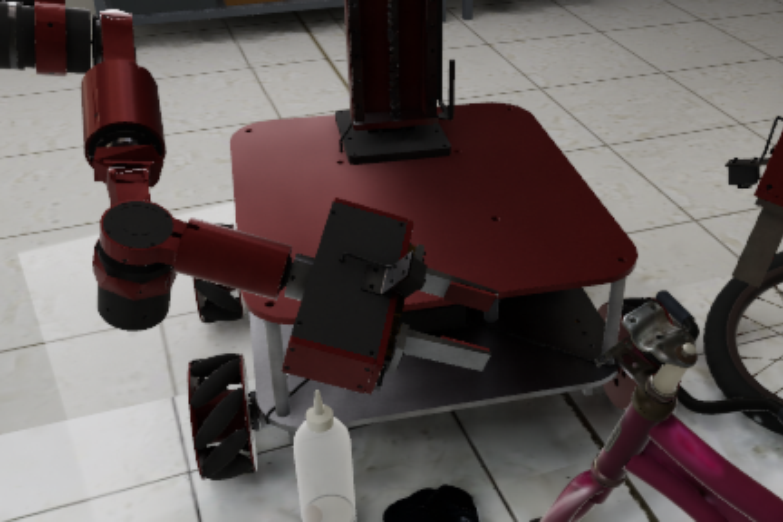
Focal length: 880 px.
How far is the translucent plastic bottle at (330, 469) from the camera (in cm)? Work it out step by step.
True size ≈ 7.2 cm
Edges: (296, 473), (353, 468)
Apparent size = √((353 - 296)² + (473 - 468)²) = 57 px
Distance from the camera = focal length × true size / apparent size = 880 × 7.2 / 57 = 111.2 cm
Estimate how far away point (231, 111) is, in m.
2.411
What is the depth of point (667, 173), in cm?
215.1
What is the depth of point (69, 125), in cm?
231.2
